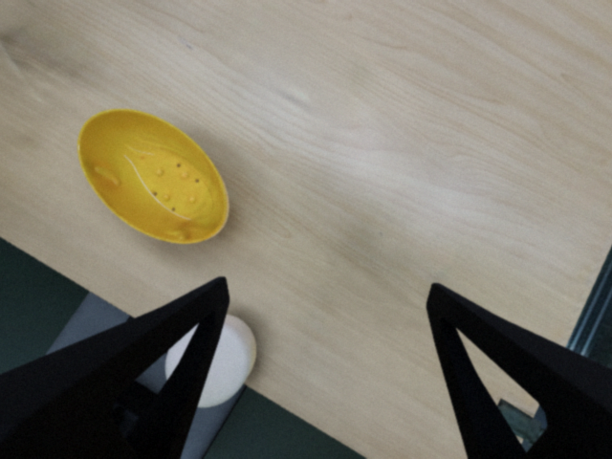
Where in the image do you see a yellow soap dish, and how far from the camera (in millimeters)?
(183, 191), 236 millimeters

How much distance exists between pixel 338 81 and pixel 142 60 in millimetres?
194

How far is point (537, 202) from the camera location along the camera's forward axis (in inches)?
9.52

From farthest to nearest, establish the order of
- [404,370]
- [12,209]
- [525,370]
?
[12,209]
[404,370]
[525,370]

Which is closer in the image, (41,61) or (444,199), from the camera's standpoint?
(444,199)

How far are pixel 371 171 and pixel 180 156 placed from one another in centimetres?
17.3

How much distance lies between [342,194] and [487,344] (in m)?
0.19

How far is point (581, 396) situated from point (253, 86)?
29.9 centimetres

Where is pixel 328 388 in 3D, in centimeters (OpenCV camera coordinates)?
(2.2, 14.4, 23.6)

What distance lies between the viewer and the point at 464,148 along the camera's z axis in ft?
0.82

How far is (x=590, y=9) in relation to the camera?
0.26 meters

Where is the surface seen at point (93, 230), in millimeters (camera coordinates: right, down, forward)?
(-194, 1, 259)

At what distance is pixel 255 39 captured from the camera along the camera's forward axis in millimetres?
271

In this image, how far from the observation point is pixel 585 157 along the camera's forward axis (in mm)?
244

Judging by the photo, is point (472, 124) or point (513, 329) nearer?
point (513, 329)

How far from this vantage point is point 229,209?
0.26 metres

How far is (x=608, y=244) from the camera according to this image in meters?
0.23

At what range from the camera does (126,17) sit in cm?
27.9
